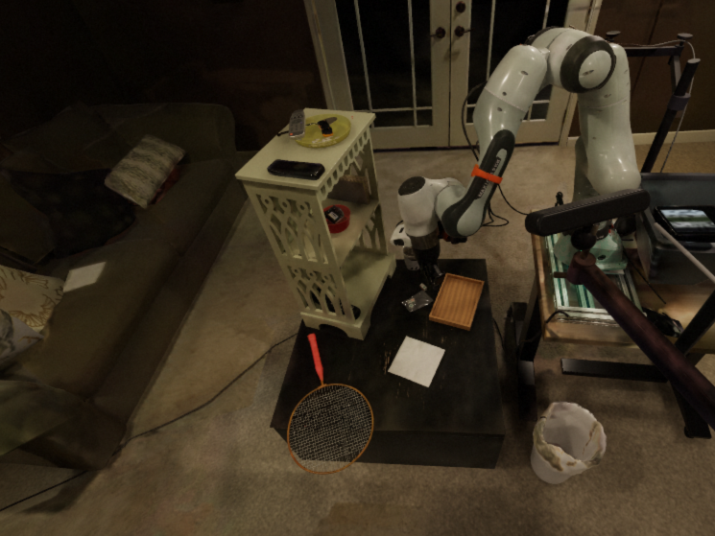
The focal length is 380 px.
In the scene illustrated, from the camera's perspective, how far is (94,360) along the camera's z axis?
1735 mm

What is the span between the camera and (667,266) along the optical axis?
988 mm

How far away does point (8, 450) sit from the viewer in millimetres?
1366

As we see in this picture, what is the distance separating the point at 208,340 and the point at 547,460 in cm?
172.6

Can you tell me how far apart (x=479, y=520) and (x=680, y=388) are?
123.8cm

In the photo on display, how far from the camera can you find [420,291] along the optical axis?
1647 mm

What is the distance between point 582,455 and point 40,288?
240.0 cm

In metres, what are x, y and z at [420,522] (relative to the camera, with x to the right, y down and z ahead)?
(0.242, 0.936, 1.386)

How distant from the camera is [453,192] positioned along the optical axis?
2.887ft

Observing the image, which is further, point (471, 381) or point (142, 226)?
point (142, 226)

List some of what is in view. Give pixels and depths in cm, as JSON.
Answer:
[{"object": "waste bin", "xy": [576, 449], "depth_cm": 133.3}, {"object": "white paper", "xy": [416, 362], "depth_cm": 141.4}, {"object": "white stand", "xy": [341, 276], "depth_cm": 129.0}, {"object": "wooden tray", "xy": [448, 306], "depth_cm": 155.5}, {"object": "racket", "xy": [314, 343], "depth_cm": 152.6}]

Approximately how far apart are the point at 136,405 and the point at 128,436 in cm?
13.3

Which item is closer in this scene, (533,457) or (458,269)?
(533,457)

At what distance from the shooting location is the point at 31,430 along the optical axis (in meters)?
1.454

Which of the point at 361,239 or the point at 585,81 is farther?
the point at 361,239

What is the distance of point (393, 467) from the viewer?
1533 mm

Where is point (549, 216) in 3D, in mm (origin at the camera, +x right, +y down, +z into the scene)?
(245, -66, 453)

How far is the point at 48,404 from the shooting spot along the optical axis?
4.994ft
